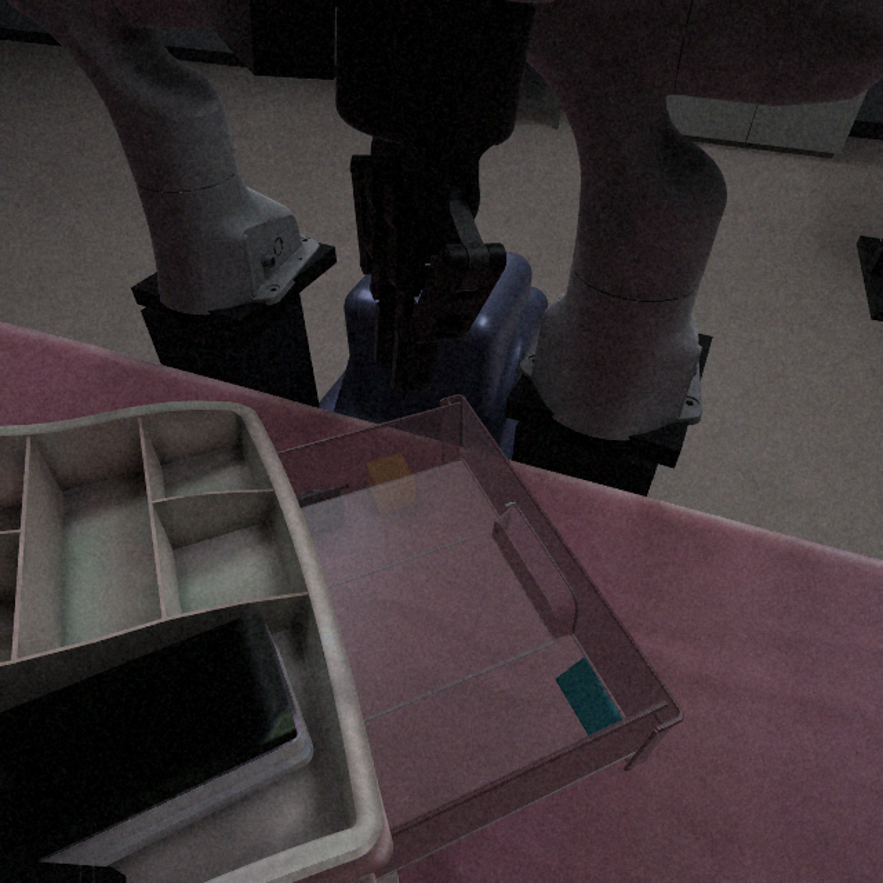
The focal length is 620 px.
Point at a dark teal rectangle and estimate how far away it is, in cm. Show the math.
Location: (581, 690)
Endpoints: (571, 707), (604, 687)
Apparent span = √((604 - 571)² + (707 - 687)²) = 39 px
Real span ≈ 1.9 cm
Distance = focal length × real span / apparent span = 620 × 1.9 / 39 = 30.2 cm
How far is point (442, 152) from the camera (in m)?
0.237
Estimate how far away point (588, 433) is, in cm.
59.1
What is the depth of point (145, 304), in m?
0.784
